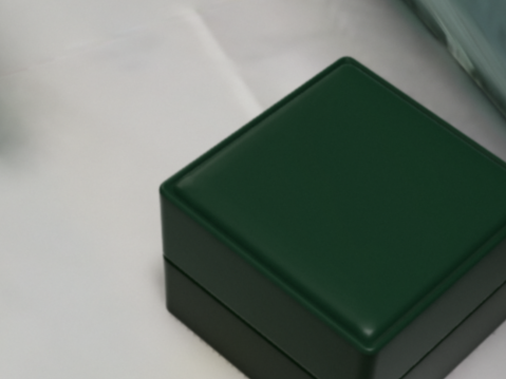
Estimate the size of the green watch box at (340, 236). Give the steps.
True size ≈ 12.8 cm
Endpoints: (223, 139), (475, 349)
Size in pixels = √((475 - 223)² + (349 - 139)²) = 328 px
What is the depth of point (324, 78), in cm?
50.6
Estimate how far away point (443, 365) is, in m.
0.500
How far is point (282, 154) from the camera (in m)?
0.477
